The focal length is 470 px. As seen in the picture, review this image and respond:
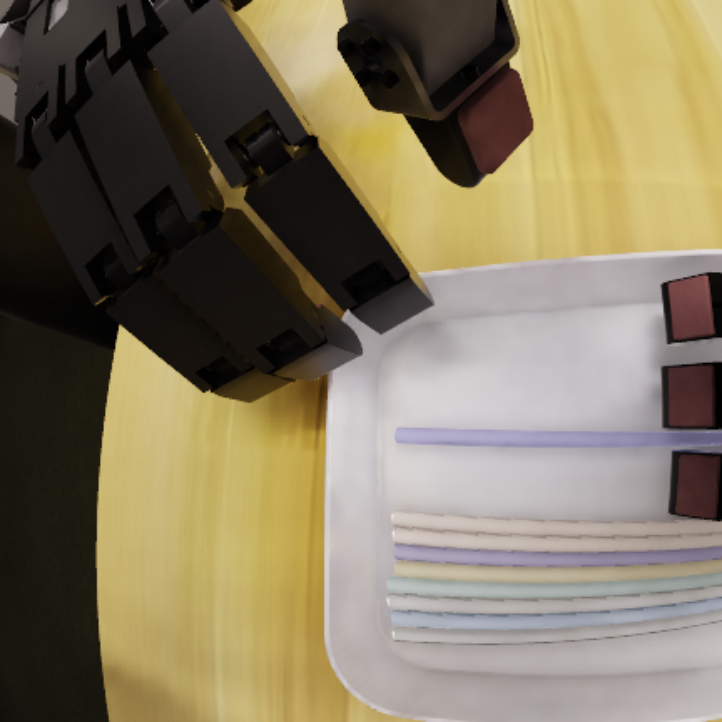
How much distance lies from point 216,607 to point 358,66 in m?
0.288

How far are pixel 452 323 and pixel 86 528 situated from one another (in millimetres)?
1683

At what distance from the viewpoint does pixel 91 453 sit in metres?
1.461

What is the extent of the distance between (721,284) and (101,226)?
0.227 metres

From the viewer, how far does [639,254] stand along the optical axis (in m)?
0.163

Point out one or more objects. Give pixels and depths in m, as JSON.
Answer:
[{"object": "light blue chopstick", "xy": [475, 619], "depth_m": 0.186}, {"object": "periwinkle chopstick", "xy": [453, 435], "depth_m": 0.211}, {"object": "pale yellow chopstick", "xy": [478, 574], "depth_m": 0.191}, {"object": "green chopstick", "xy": [400, 585], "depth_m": 0.204}, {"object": "beige-grey chopstick", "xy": [570, 542], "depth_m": 0.178}]

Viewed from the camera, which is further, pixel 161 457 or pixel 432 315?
pixel 161 457

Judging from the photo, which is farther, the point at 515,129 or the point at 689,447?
the point at 689,447

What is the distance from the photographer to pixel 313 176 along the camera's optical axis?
5.21 inches

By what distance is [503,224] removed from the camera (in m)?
0.236

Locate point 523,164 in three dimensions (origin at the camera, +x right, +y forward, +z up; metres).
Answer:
(0.091, 0.240, 0.114)

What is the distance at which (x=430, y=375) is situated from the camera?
0.757 ft

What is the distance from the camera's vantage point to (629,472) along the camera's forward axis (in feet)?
0.592

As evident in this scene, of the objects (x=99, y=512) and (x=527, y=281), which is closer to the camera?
(x=527, y=281)

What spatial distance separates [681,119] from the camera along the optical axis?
0.673ft

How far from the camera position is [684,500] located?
0.463ft

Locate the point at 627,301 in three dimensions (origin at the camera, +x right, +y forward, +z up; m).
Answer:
(0.126, 0.195, 0.029)

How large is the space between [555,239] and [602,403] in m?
0.089
